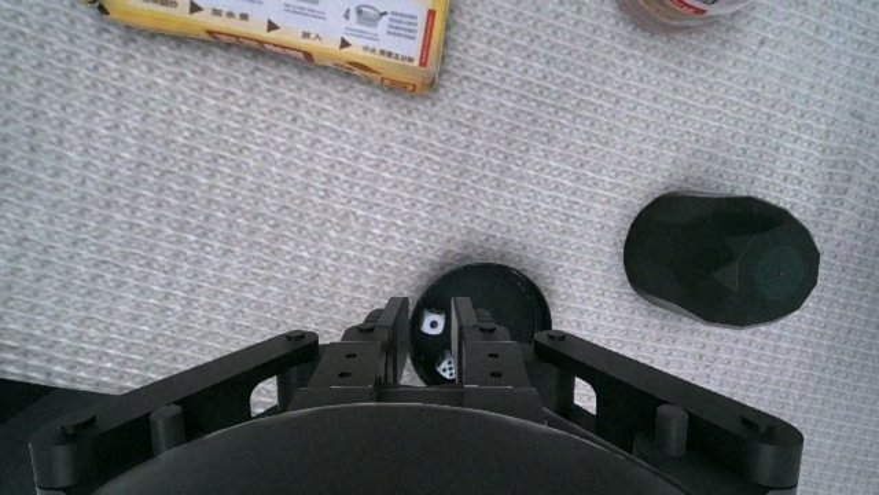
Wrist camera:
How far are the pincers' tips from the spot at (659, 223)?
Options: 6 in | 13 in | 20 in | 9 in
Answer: 6 in
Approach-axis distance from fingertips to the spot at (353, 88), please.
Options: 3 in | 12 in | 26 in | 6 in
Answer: 3 in
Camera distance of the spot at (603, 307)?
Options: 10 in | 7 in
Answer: 10 in
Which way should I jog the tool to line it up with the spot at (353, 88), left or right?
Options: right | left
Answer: left
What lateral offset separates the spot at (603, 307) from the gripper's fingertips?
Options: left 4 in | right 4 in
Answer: right 4 in
